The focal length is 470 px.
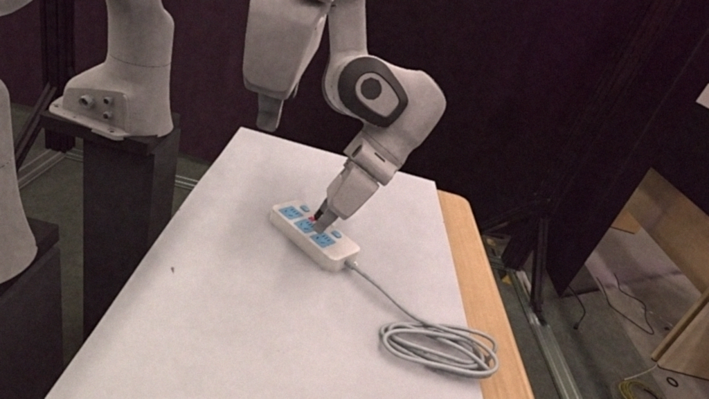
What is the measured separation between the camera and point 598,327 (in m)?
1.995

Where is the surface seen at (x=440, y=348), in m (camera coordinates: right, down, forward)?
(0.126, 0.220, 0.697)

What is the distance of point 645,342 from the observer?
1998 mm

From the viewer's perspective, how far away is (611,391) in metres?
1.676

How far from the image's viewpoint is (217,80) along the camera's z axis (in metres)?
2.002

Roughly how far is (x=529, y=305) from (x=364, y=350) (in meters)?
1.496

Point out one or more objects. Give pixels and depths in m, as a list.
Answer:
- grey coiled power cord (446,365): 0.645 m
- white power strip (298,215): 0.836 m

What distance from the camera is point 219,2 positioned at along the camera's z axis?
1.873 m

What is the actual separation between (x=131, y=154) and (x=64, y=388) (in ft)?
1.800

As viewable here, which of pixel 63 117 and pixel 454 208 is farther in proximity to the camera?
pixel 454 208

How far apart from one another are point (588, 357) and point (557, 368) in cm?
21.8

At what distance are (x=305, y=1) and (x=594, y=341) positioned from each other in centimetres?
198.5

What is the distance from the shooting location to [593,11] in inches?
73.61

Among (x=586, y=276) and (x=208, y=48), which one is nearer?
(x=208, y=48)

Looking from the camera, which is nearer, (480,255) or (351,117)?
(480,255)

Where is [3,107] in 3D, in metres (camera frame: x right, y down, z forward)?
(-0.365, -0.095, 0.492)

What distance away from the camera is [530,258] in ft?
7.634

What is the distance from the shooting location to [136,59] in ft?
2.836
